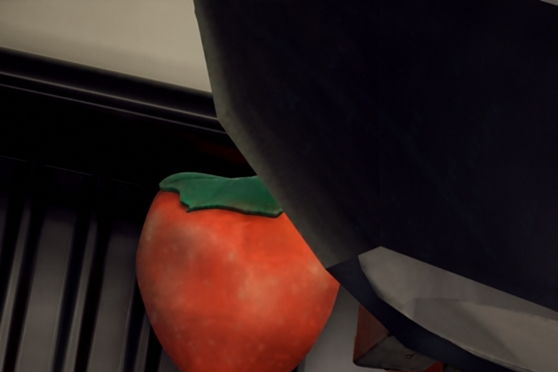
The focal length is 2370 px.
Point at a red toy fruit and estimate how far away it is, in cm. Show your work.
Pixel: (217, 255)
Opposite edges: (157, 193), (292, 370)
Size in pixels = √((292 - 157)² + (370 - 193)²) = 223 px
Actual size ≈ 5.4 cm
Depth = focal length · actual size / size in pixels = 2370 · 5.4 / 223 = 57.4 cm
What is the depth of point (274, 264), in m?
0.558
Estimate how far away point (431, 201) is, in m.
0.227
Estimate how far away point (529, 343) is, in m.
0.256
